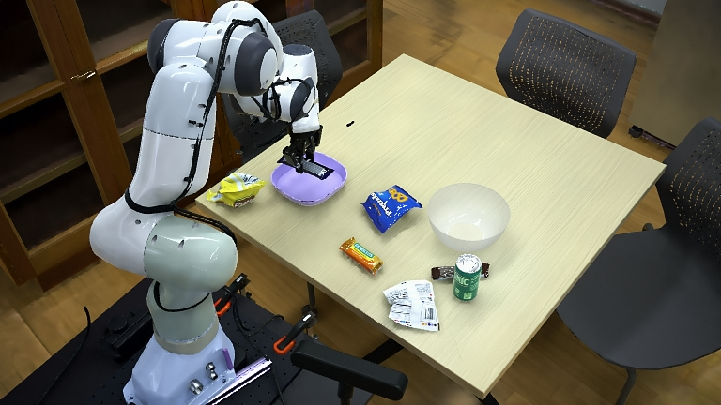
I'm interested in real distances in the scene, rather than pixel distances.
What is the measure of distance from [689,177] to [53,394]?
65.33 inches

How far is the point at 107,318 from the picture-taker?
1523mm

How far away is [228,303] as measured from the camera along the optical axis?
4.996 ft

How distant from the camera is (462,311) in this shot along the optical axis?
1.567 metres

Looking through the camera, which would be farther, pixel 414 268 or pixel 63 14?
pixel 63 14

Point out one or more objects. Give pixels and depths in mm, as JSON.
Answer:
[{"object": "white snack bag", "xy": [420, 302], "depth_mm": 1539}, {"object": "yellow chip bag", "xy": [236, 187], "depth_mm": 1775}, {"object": "gray chair", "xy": [605, 131], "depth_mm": 2213}, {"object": "orange snack bar", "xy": [354, 246], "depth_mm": 1682}, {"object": "green soda can", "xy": [467, 290], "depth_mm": 1551}, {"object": "translucent white bowl", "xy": [448, 207], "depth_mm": 1765}]

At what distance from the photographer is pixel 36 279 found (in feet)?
8.250

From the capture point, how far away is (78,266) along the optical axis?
2.594 metres

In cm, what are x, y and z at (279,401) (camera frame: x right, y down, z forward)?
(-15.9, 38.9, 135.8)

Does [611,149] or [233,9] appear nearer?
[233,9]

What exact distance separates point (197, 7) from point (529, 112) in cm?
115.0

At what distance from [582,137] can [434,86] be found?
486 millimetres

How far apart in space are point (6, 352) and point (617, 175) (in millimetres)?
2042

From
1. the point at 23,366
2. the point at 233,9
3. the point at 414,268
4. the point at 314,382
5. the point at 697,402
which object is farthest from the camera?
the point at 23,366

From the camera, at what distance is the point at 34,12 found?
6.396ft

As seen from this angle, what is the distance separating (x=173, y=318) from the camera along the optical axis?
1.197 m

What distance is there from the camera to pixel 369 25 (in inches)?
119.17

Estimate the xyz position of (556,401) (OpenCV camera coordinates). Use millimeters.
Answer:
(615, 627, 2184)
